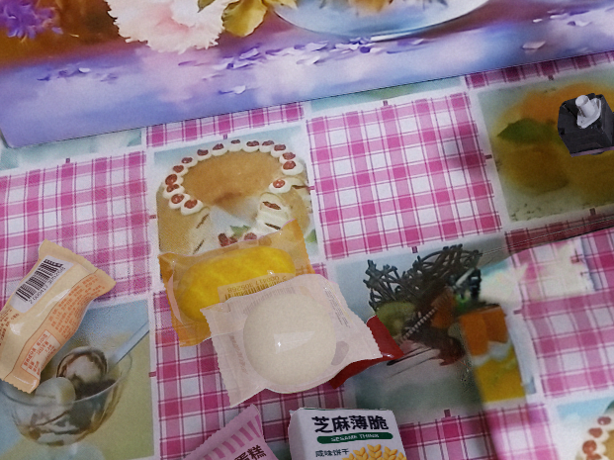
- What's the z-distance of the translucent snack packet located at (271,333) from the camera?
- 61.1 cm
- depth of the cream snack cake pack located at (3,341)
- 67.2 cm
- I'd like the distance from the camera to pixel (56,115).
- 77.9 cm
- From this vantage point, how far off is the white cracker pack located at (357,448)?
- 60.0 cm
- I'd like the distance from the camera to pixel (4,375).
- 67.7 cm
